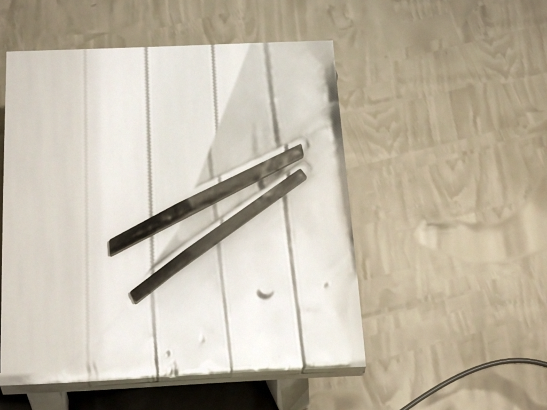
Q1. From pixel (71, 115), how far is the long dark bar @ (212, 241)? [metres] A rough figure will do.
A1. 0.3 m

Q2. What distance is pixel (227, 176) from the camera at? [metres] A rough figure will do.
A2. 2.3 m

Q3. Estimate how far from the lens the long dark bar @ (212, 241) is. [metres] A rough figure will do.
A3. 2.2 m

Q4. How far apart are pixel (108, 375) and pixel (106, 76) in real space, point to point? [metres] A rough figure will do.
A4. 0.5 m

Q5. Give me the range from the camera to pixel (106, 76). [metres] A rough figure will do.
A5. 2.3 m

Q6. Distance, pixel (54, 269) to pixel (187, 102)? [metres] A rough figure will do.
A6. 0.3 m

